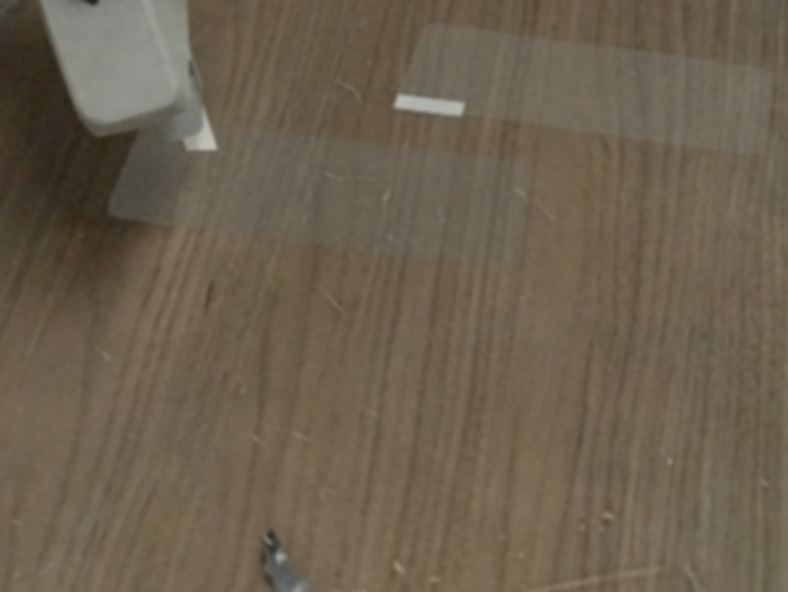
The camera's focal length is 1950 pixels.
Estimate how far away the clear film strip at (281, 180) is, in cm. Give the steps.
Actual size ≈ 15.2 cm
Endpoints: (126, 158), (527, 215)
Apparent size = √((527 - 126)² + (215 - 158)²) = 405 px
Depth = focal length · actual size / apparent size = 1950 · 15.2 / 405 = 73.2 cm
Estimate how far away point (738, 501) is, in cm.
65.8
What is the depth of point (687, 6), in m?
0.865
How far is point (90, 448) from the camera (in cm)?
68.2
